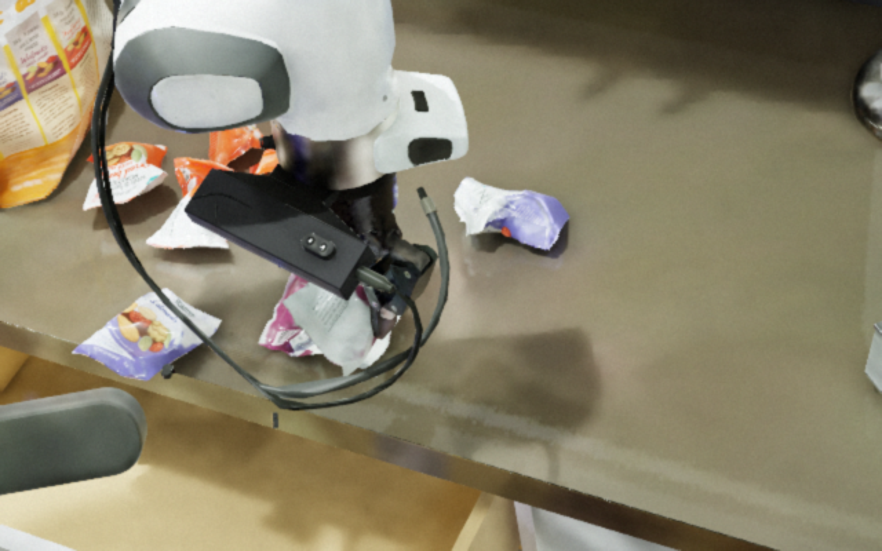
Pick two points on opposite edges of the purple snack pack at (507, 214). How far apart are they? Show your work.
Real span ≈ 9.5 cm
Edge pixels: (455, 203), (563, 226)
Apparent span = √((563 − 455)² + (226 − 203)²) = 110 px
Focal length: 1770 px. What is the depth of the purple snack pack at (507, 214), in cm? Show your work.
Depth = focal length × real span ÷ apparent span = 1770 × 9.5 ÷ 110 = 152.9 cm
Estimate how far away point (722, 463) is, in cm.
132.4
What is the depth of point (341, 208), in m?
1.211
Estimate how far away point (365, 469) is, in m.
1.577
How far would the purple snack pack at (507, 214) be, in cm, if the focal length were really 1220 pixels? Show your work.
Depth = focal length × real span ÷ apparent span = 1220 × 9.5 ÷ 110 = 105.4 cm
